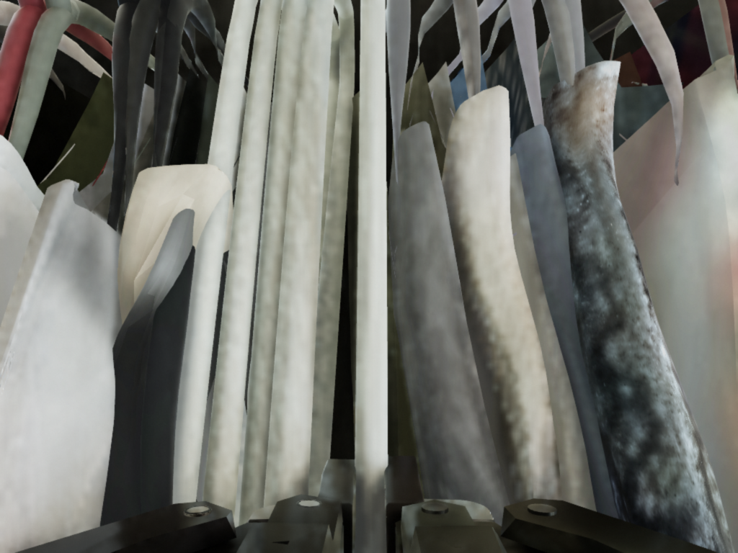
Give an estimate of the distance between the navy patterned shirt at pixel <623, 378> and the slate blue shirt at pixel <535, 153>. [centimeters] The actual distance between the navy patterned shirt at pixel <623, 378> and the slate blue shirt at pixel <535, 153> is close to 7.7 cm.
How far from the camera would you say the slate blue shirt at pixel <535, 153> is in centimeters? The slate blue shirt at pixel <535, 153> is at a depth of 21.2 cm.
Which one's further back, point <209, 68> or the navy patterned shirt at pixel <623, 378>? Between point <209, 68> and the navy patterned shirt at pixel <623, 378>, the one lying at greater depth is point <209, 68>.
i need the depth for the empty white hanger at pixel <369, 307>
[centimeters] The picture puts the empty white hanger at pixel <369, 307> at a depth of 17.6 cm.
